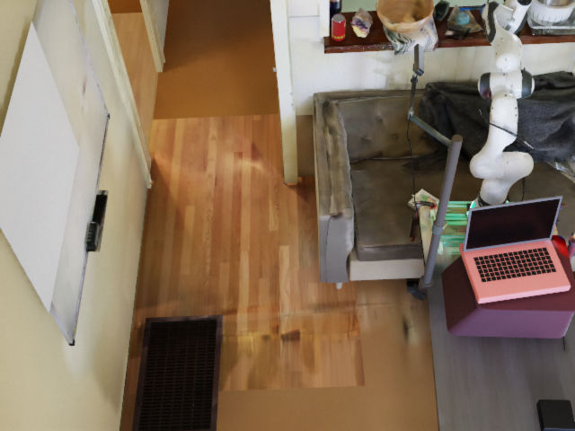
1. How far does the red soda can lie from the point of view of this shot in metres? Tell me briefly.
Somewhere near 3.65 m.
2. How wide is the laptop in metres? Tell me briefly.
I'd say 0.37 m.
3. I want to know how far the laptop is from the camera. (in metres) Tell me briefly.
3.00 m.
